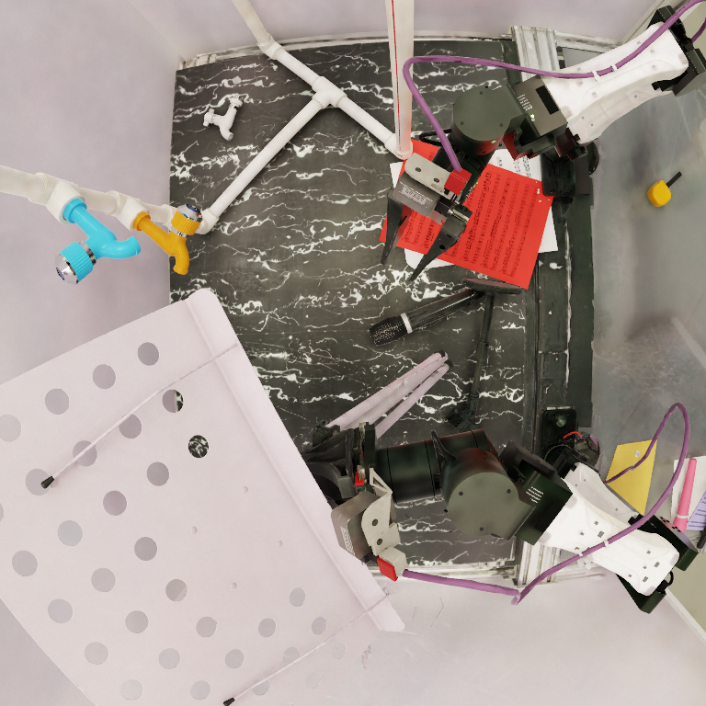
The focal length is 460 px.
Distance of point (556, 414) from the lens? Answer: Approximately 82.2 cm
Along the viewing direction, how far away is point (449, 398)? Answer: Approximately 85.5 cm
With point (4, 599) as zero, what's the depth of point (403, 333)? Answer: Approximately 59.4 cm
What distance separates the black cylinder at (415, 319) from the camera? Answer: Approximately 80.5 cm
